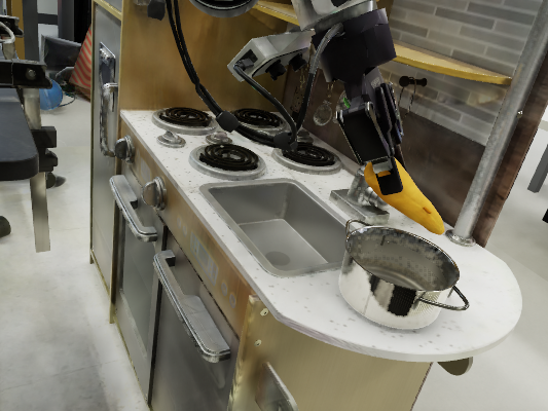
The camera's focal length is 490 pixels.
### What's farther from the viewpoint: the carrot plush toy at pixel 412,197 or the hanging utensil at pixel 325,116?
The hanging utensil

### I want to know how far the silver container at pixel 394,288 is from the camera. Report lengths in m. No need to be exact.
0.50 meters

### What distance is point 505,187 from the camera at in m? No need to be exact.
0.70 meters

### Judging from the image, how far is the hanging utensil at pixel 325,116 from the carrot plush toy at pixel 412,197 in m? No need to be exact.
0.48 meters

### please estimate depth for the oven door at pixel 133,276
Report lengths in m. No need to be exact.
1.08 meters

